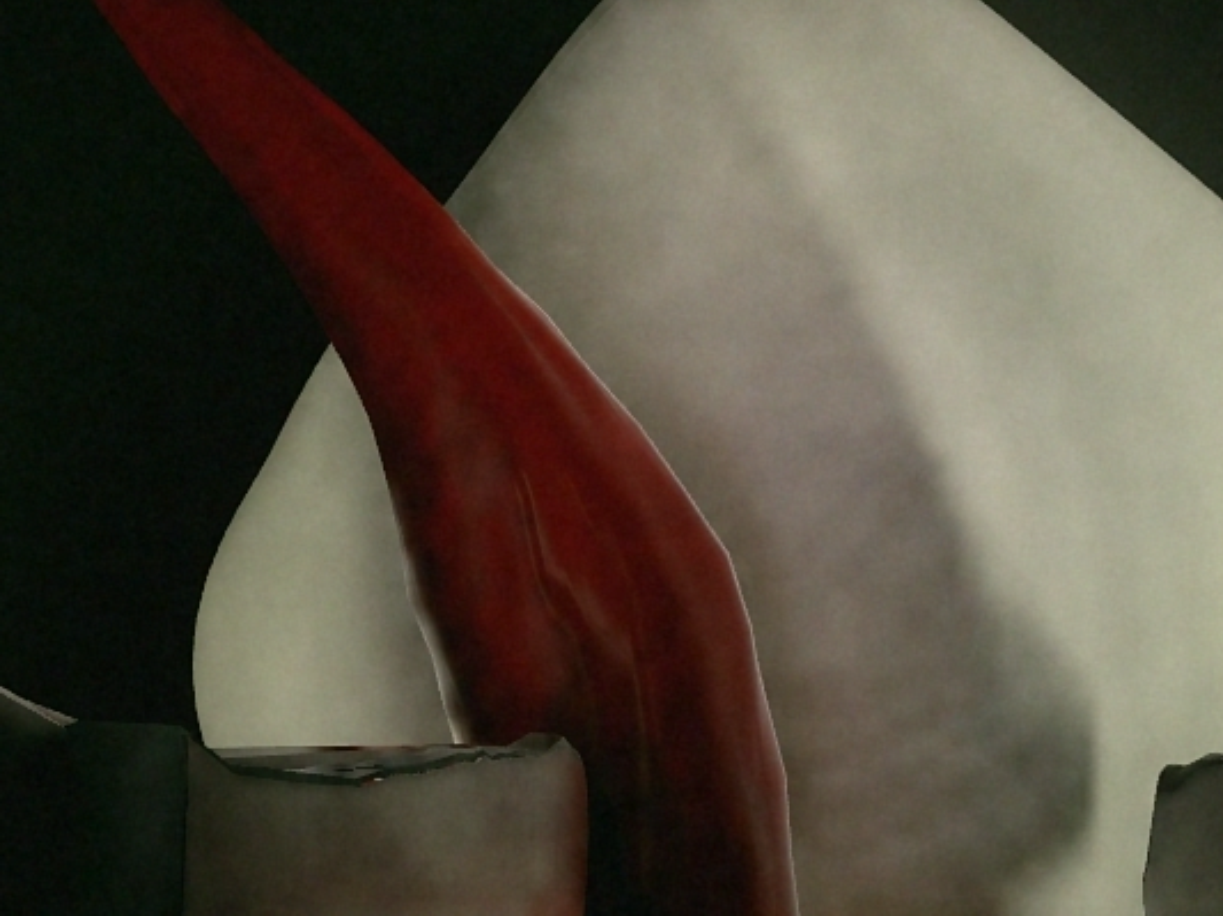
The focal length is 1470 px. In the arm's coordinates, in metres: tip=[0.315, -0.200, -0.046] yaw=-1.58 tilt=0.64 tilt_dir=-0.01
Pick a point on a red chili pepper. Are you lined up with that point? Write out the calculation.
Red chili pepper: at (577, 591)
Going straight down, the gripper lands at: (831, 700)
Error right in the picture ≈ -0.019 m
Error up in the picture ≈ 0.009 m
Picture right, in the arm's axes = (cos(yaw), sin(yaw)) = (cos(-1.58), sin(-1.58)) = (-0.009, -1.000)
Picture up, in the arm's axes = (-sin(yaw), cos(yaw)) = (1.000, -0.009)
Move = error right × picture right + error up × picture up = -0.019 × (-0.009, -1.000) + 0.009 × (1.000, -0.009) = (0.009, 0.019) m
Target = tip + move = (0.315, -0.200) + (0.009, 0.019) = (0.324, -0.181) m
Length of the move = √(0.009² + 0.019²) = 0.021 m
Lined up (within 0.02 m)? 0.021 ≥ 0.02, so no
